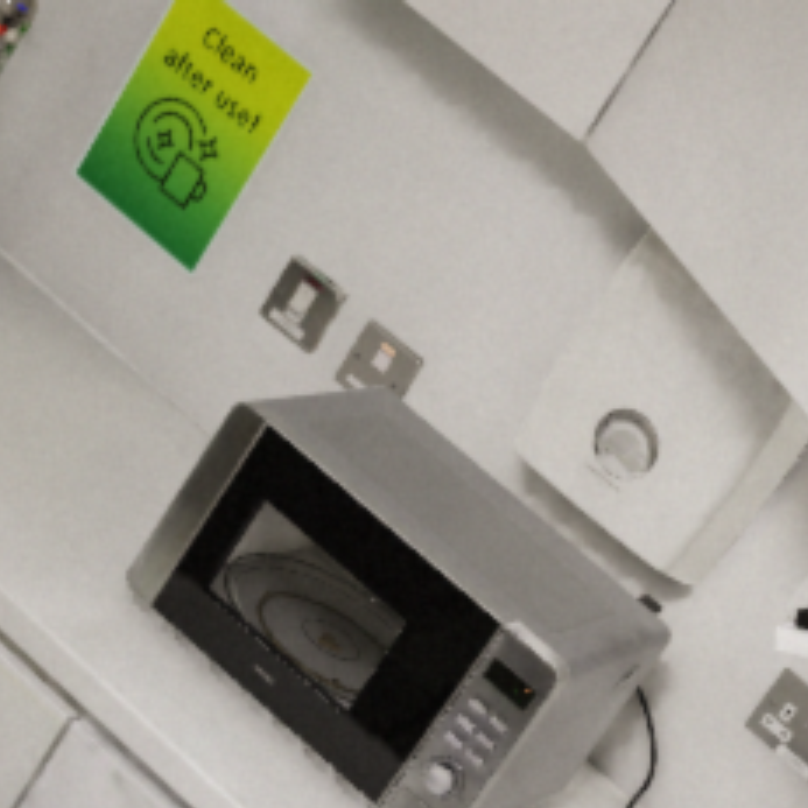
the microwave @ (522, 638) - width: 0.51 m
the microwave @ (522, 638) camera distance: 2.61 m
